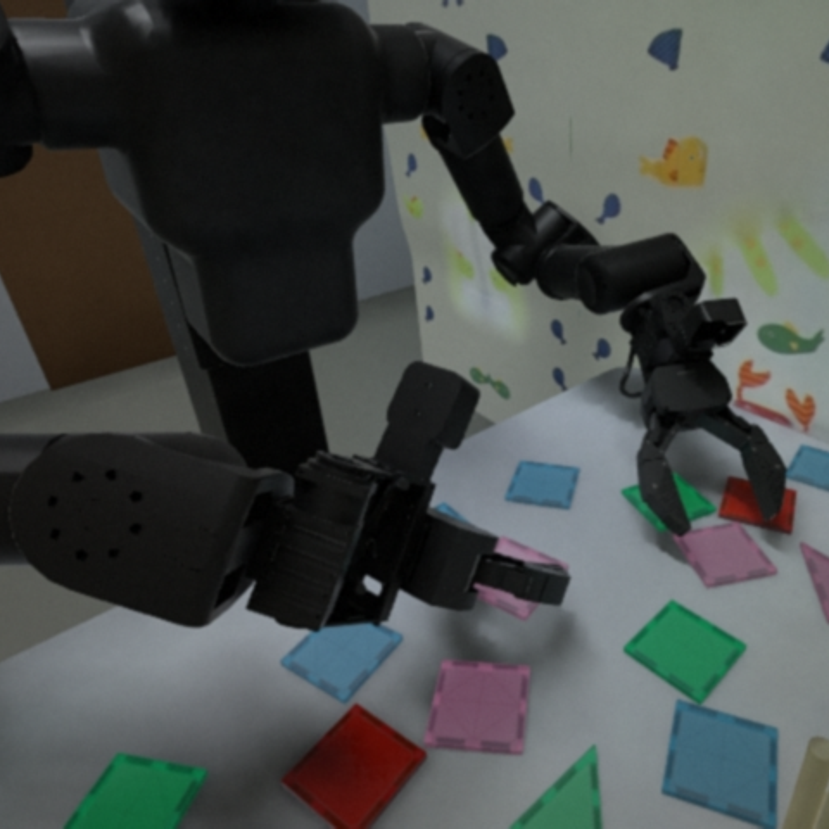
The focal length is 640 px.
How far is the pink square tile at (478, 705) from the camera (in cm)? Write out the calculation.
True size ≈ 7.6 cm
Edges: (432, 702), (526, 710)
Size in pixels = √((526 - 432)² + (710 - 702)²) = 94 px
Depth = focal length × true size / size in pixels = 640 × 7.6 / 94 = 51.7 cm
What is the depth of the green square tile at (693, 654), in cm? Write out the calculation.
True size ≈ 7.6 cm
Edges: (647, 622), (725, 676)
Size in pixels = √((725 - 647)² + (676 - 622)²) = 95 px
Depth = focal length × true size / size in pixels = 640 × 7.6 / 95 = 51.2 cm
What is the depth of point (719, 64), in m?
0.732
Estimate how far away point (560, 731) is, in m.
0.494
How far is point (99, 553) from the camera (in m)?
0.297
